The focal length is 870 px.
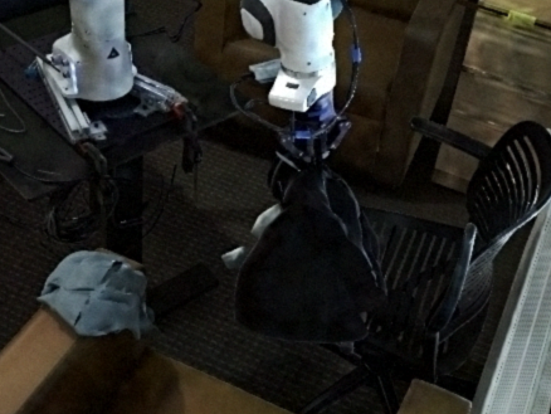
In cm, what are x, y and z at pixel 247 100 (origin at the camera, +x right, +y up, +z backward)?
(-6.7, 25.5, -207.5)

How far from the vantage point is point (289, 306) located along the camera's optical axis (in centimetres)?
149.4

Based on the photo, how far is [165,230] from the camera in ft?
9.09

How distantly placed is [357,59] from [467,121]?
4.855 ft

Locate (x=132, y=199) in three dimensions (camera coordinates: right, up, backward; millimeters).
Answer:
(-338, 18, -2070)

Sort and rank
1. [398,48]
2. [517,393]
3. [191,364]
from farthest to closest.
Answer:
[398,48], [191,364], [517,393]

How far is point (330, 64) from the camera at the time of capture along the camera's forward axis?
1.39 meters

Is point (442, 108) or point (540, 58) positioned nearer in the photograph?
point (540, 58)

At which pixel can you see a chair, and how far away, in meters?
(452, 318), 1.678 meters

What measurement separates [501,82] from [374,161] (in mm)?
483

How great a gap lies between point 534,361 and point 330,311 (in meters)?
0.48

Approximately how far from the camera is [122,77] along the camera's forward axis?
190.3 cm

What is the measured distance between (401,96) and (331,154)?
13.73 inches

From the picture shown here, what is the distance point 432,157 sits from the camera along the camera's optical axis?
3.18 meters

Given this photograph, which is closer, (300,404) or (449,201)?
(300,404)

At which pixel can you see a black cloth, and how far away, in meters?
(333, 254), 1.557 meters

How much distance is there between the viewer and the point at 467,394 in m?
2.29

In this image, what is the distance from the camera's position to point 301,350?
96.98 inches

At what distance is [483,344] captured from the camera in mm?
2543
